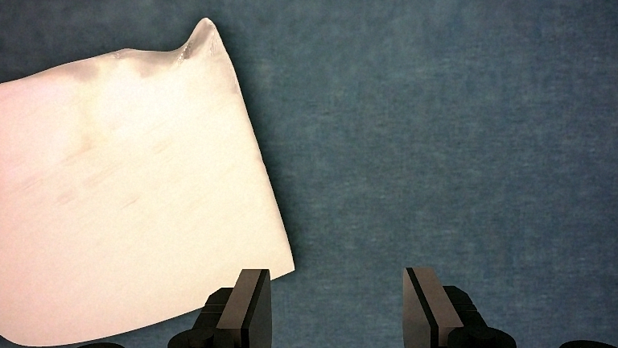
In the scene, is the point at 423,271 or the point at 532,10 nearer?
the point at 423,271

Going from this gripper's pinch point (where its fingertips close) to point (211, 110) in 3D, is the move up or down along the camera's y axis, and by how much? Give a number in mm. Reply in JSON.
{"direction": "up", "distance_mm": 82}

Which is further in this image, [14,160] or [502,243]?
[502,243]

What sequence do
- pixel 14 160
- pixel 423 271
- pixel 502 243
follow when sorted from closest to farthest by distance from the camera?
pixel 423 271
pixel 14 160
pixel 502 243

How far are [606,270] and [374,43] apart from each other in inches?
10.67

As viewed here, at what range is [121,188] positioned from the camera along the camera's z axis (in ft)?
1.527

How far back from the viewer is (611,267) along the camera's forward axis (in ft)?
1.646

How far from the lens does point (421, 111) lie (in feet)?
1.574

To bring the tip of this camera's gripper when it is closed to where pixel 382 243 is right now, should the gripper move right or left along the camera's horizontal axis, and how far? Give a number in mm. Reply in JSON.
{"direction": "right", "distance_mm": 54}

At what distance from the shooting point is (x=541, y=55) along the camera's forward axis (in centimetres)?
47.0

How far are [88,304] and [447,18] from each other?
14.39 inches

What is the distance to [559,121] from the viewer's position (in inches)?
18.86

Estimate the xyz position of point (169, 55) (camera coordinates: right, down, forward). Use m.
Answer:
(-0.106, -0.090, 0.455)

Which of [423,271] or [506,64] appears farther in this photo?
[506,64]

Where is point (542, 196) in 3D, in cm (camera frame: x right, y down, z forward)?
(19.2, 1.9, 49.1)

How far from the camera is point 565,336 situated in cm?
51.4

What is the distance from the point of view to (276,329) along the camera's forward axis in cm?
51.8

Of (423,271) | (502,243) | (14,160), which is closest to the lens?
(423,271)

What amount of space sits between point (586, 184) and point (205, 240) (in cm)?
31.0

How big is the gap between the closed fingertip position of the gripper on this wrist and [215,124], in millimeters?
320

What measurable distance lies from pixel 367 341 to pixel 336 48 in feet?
0.819

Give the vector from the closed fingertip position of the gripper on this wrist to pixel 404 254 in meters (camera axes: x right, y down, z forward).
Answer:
(0.073, 0.033, 0.352)

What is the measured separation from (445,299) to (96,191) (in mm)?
388

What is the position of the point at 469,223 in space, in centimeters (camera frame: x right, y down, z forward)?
(13.3, 4.1, 49.7)

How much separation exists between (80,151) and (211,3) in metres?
0.152

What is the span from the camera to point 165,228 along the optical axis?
46.8 centimetres

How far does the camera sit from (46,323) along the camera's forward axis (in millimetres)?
499
